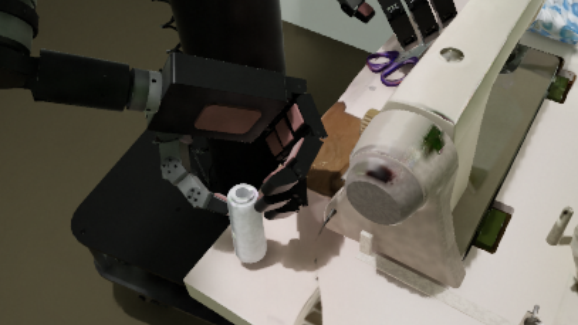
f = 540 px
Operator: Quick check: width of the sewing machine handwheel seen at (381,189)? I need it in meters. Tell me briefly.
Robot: It's about 0.080 metres across.
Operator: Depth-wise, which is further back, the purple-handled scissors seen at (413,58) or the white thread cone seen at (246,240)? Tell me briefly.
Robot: The purple-handled scissors is the more distant one.
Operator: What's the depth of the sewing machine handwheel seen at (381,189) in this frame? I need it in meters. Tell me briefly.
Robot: Maybe 0.519 metres.
